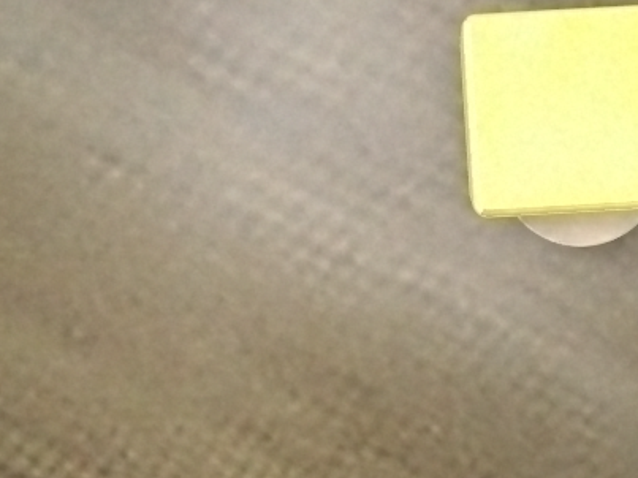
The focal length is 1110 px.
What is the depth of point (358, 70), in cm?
21.4
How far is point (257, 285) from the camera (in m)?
0.218
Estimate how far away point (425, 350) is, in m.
0.220
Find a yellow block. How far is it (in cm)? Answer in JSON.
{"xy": [597, 79], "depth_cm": 15.7}
